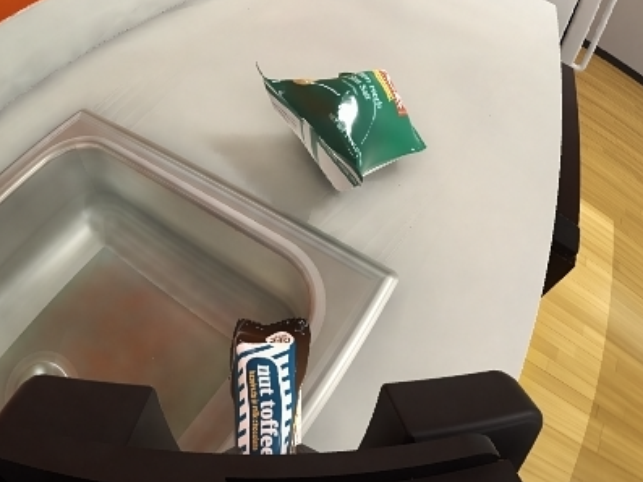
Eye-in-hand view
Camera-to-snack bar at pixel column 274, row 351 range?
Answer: 151 mm.
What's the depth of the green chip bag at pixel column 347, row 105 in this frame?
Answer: 257 mm.
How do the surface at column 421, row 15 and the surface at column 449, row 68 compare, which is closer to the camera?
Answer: The surface at column 449, row 68.
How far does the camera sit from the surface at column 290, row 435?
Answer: 133 mm.
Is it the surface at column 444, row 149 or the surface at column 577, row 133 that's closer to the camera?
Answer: The surface at column 444, row 149.
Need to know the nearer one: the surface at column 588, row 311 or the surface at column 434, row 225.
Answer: The surface at column 434, row 225.
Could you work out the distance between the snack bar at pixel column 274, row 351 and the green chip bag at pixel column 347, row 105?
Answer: 179 mm.
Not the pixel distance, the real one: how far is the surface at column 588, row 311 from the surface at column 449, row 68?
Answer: 1337 mm.
